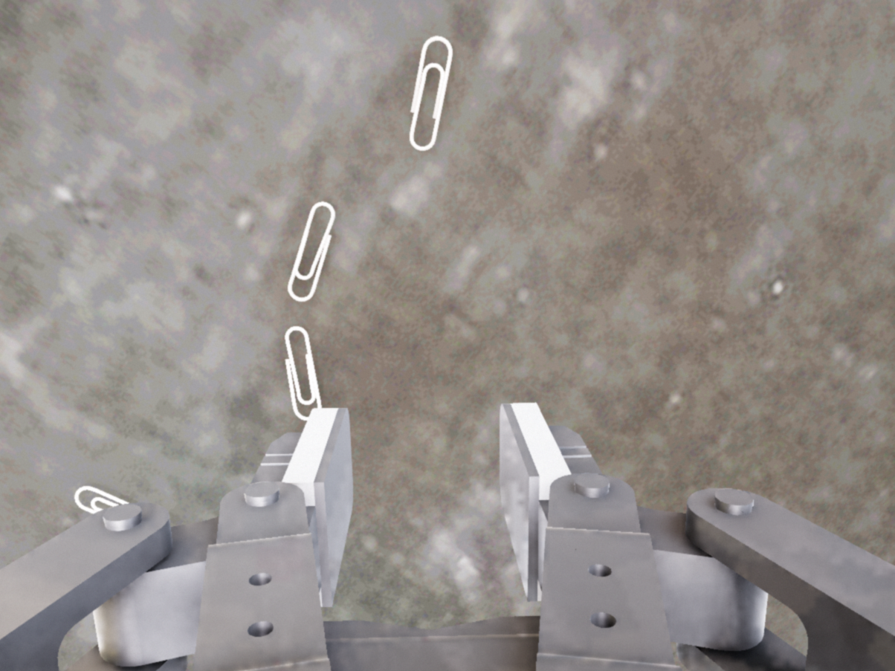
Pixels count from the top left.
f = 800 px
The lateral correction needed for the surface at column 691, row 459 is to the right.
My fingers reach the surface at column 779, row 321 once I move 0.103 m to the right, 0.009 m up and 0.081 m forward.
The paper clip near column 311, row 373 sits 0.086 m from the gripper's fingertips.
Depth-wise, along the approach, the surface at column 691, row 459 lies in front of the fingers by 0.081 m.
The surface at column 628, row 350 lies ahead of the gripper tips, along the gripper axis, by 0.081 m.
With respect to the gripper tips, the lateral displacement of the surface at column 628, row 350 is 0.060 m to the right.
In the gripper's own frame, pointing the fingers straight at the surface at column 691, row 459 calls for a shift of 0.082 m to the right and 0.035 m down.
